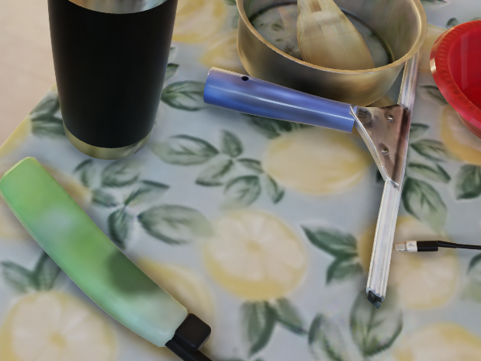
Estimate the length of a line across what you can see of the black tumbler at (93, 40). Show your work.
Physical span ≈ 8.1 cm
Edge pixels: (50, 39), (170, 44)
Span in the image = √((170 − 50)² + (44 − 39)²) = 120 px
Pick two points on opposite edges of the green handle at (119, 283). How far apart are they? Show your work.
Physical span ≈ 3.6 cm
Edge pixels: (99, 305), (137, 266)
Span in the image = √((137 − 99)² + (305 − 266)²) = 54 px
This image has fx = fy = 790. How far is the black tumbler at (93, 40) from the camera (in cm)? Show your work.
Distance from the camera = focal length × physical span / span in the image = 790 × 8.1 / 120 = 53.3 cm
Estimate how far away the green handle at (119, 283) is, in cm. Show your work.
Distance from the camera = focal length × physical span / span in the image = 790 × 3.6 / 54 = 52.7 cm
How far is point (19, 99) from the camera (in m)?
1.638
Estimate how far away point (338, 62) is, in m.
0.687
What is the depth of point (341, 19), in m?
0.699
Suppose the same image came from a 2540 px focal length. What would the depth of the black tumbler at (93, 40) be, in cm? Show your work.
Distance from the camera = focal length × physical span / span in the image = 2540 × 8.1 / 120 = 171.4 cm
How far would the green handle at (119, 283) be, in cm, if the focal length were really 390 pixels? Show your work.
Distance from the camera = focal length × physical span / span in the image = 390 × 3.6 / 54 = 26.0 cm
